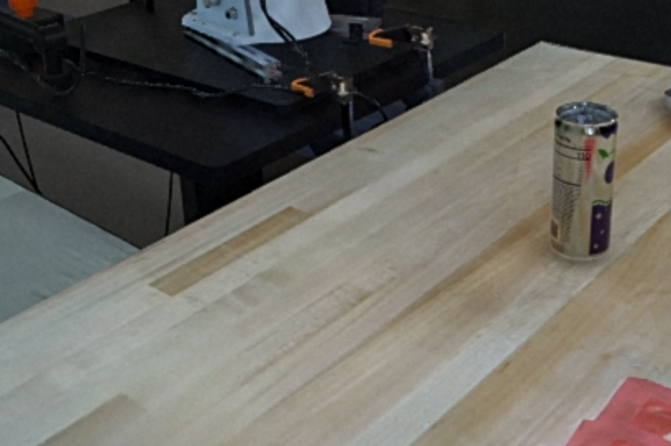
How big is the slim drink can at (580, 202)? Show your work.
True span ≈ 14.1 cm
Edges: (577, 260), (587, 101)
Apparent span = √((587 - 577)² + (260 - 101)²) = 159 px
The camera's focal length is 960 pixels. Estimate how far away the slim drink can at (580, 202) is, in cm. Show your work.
Depth = focal length × true span / apparent span = 960 × 14.1 / 159 = 85.1 cm
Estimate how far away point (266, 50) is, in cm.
136.1
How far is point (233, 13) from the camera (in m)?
1.311
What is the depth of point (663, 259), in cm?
85.5
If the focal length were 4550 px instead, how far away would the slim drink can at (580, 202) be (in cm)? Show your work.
Depth = focal length × true span / apparent span = 4550 × 14.1 / 159 = 403.5 cm
